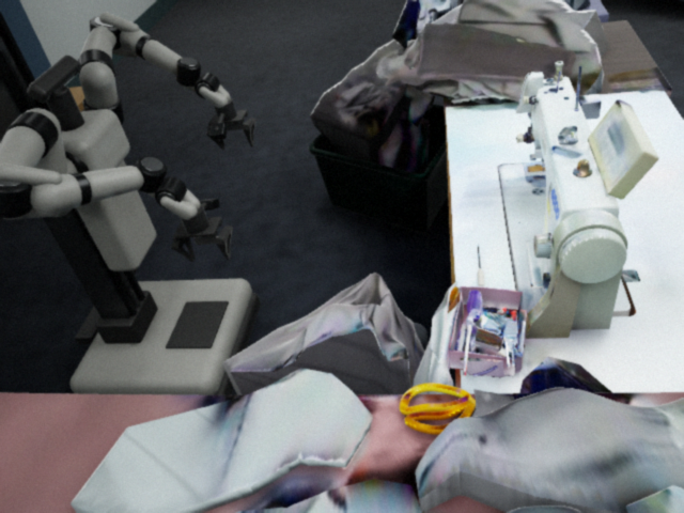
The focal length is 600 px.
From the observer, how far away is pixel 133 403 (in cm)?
95.4

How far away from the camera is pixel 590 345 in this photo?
93.9 centimetres

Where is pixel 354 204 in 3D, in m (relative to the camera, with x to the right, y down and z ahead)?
(0.052, -0.219, 2.522)

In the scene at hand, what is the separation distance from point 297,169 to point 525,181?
1.748 m

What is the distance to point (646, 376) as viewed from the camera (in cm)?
88.0

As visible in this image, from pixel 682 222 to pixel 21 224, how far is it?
285.6 centimetres

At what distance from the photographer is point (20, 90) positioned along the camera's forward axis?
4.634 ft

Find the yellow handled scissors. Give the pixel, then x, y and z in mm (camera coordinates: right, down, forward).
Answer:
(464, 406), at (172, 211, 837)

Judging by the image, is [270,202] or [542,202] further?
[270,202]

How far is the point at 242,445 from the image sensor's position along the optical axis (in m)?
0.833

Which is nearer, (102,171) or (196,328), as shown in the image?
(102,171)

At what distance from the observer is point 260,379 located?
3.618 ft

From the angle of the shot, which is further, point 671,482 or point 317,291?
point 317,291

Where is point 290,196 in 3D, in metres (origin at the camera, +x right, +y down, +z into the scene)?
(-0.238, -0.278, 2.746)

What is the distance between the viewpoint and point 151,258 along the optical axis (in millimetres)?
2545

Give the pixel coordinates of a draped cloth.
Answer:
(352, 375)

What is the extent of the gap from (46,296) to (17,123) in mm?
1399

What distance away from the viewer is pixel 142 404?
0.949 metres

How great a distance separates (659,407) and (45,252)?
2.632 meters

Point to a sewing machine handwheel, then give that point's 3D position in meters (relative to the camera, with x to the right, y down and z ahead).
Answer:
[600,265], at (0.363, 0.013, 0.841)
